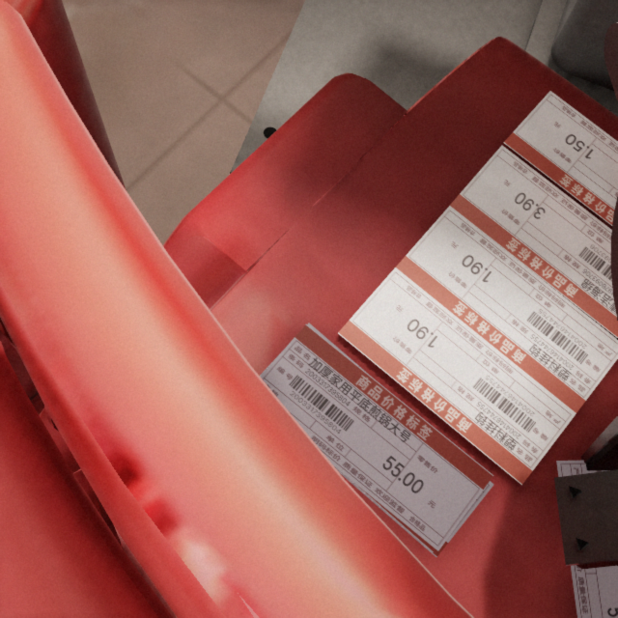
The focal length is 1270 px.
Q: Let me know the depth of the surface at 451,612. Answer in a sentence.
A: The estimated depth of the surface at 451,612 from the camera is 19.0 centimeters.
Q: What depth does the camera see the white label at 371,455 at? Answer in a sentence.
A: The photo places the white label at 371,455 at a depth of 48.2 centimeters.
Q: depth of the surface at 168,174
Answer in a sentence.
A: The distance from the camera to the surface at 168,174 is 133.5 centimeters.
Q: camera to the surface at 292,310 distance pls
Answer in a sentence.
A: From the viewpoint of this photo, the surface at 292,310 is 50.6 centimeters away.
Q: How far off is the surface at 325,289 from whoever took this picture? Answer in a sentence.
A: The distance between the camera and the surface at 325,289 comes out to 51.2 centimeters.
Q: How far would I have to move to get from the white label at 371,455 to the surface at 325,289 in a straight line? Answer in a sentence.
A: The actual distance between the white label at 371,455 and the surface at 325,289 is close to 7.2 centimeters.
